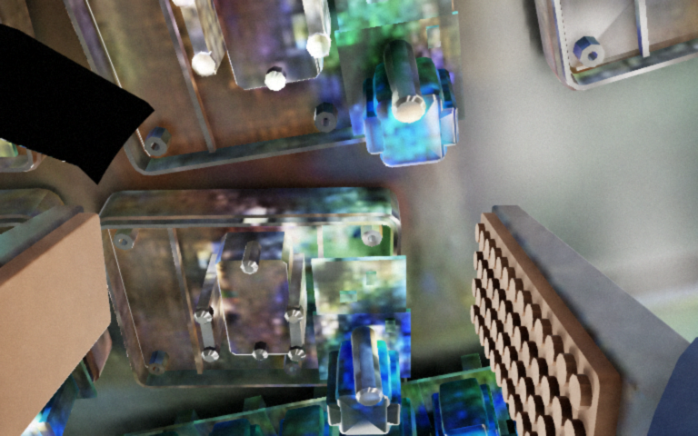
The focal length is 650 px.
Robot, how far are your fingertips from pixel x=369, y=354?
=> 0.08 metres.
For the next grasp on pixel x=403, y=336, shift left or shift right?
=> From what I can see, right.
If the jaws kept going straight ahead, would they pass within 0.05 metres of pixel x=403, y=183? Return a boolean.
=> True
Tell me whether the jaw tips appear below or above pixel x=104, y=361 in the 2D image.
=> The jaw tips appear above pixel x=104, y=361 in the 2D image.
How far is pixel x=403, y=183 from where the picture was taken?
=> It's about 0.21 metres away.
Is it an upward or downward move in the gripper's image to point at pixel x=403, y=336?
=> Down, in its own frame.
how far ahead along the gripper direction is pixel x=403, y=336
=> 0.07 metres ahead.
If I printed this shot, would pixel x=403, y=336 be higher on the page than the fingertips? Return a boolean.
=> False.
